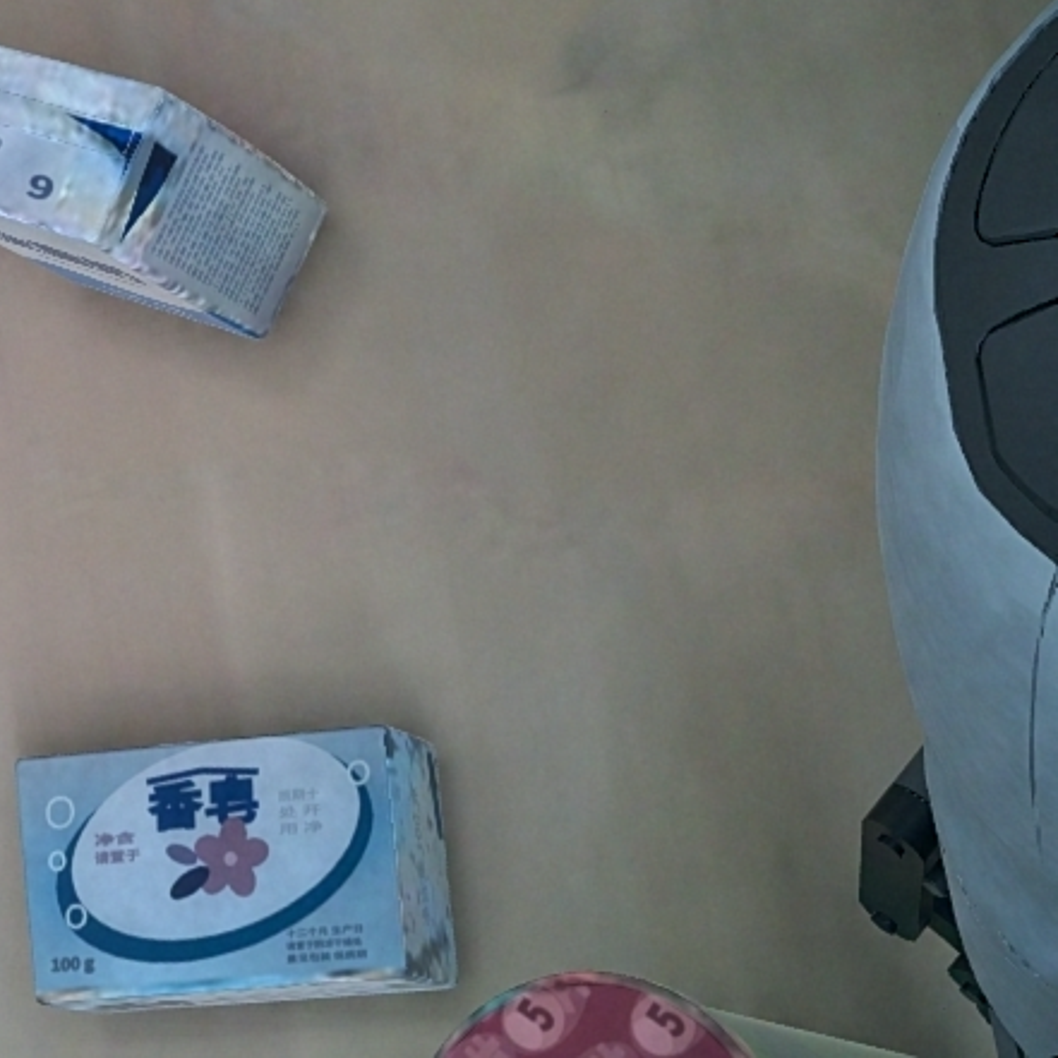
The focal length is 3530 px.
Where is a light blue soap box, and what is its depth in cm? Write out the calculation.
Location: (358, 862)
Edges: (26, 891), (446, 853)
Span in the image = √((446 - 26)² + (891 - 853)²) = 422 px
Physical span ≈ 10.4 cm
Depth = focal length · physical span / span in the image = 3530 · 10.4 / 422 = 87.0 cm
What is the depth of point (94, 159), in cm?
82.9
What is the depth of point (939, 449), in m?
0.35
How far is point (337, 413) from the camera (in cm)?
90.1
